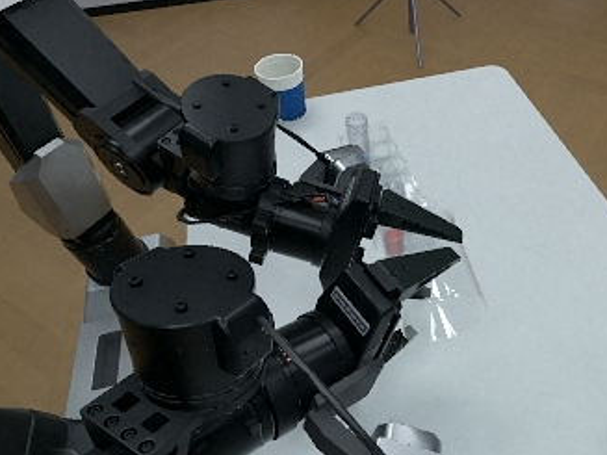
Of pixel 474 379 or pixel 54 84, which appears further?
pixel 474 379

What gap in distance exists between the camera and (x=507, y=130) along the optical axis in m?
0.732

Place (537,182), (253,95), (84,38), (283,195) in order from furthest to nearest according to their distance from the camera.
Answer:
1. (537,182)
2. (84,38)
3. (283,195)
4. (253,95)

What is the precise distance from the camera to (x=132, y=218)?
183.4cm

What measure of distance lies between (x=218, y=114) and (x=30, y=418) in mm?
425

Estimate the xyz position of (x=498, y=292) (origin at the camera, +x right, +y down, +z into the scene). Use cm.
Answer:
(24.1, 8.0, 52.9)

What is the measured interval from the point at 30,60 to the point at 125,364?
458 mm

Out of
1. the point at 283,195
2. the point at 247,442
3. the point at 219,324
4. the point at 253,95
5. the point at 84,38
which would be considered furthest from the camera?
the point at 84,38

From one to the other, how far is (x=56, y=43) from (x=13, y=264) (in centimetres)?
160.8

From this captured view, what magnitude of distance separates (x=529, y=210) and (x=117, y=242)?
22.99 inches

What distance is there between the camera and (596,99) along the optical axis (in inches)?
71.25

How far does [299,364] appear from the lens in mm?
181

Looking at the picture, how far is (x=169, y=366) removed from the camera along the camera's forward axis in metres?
0.206

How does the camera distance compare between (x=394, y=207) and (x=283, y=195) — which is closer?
(x=394, y=207)

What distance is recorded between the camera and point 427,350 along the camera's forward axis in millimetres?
500

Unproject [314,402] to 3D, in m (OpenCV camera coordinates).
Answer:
(0.008, 0.100, 0.260)

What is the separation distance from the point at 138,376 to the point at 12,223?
1.937m

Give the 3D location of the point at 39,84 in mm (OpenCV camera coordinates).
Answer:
(-177, -97, 395)

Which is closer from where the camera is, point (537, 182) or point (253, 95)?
point (253, 95)

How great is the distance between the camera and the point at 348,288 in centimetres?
27.6

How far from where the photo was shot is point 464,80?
2.790 ft

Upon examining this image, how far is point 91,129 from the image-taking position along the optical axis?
0.396 metres

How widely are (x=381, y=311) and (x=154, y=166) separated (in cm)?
22.5
